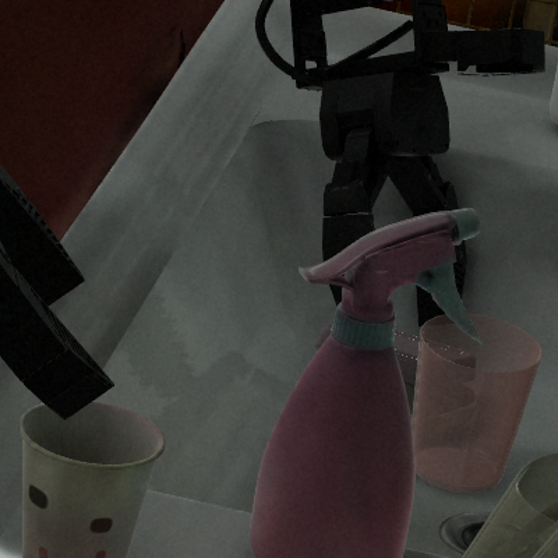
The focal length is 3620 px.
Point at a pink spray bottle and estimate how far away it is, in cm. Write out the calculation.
Location: (324, 465)
Opposite edges: (267, 442), (415, 463)
Apparent span = sqrt((415 - 267)^2 + (463 - 442)^2) = 149 px
True span: about 7.7 cm
Distance from the camera = focal length * true span / apparent span = 3620 * 7.7 / 149 = 187.1 cm
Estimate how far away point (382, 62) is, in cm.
241.1
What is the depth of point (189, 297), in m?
2.280
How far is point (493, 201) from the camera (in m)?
2.498
